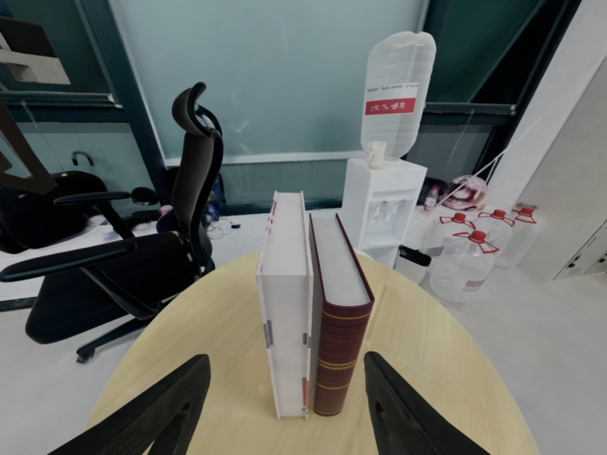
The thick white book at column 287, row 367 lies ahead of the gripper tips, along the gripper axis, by 93 millimetres.
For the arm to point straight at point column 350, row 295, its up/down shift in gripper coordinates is 19 millimetres down.
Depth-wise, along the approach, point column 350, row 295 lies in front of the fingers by 79 millimetres.
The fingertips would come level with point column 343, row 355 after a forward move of 83 millimetres.
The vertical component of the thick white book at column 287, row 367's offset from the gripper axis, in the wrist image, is 109 millimetres down.
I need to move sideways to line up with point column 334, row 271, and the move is 36 millimetres to the right.
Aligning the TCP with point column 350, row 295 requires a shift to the right.
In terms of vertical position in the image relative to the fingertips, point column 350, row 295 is further up.
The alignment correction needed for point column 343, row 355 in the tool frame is 44 millimetres to the right and 83 millimetres down.
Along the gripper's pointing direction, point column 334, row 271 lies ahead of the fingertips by 107 millimetres.
